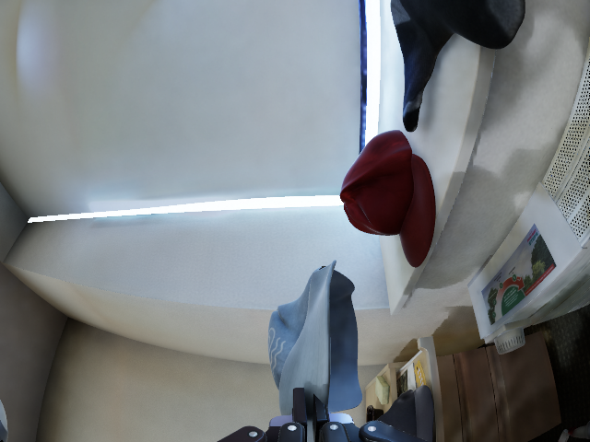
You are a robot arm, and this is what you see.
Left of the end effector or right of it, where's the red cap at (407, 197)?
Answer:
Right.
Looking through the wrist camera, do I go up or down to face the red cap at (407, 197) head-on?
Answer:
Up.
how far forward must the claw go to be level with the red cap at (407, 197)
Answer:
217 millimetres.
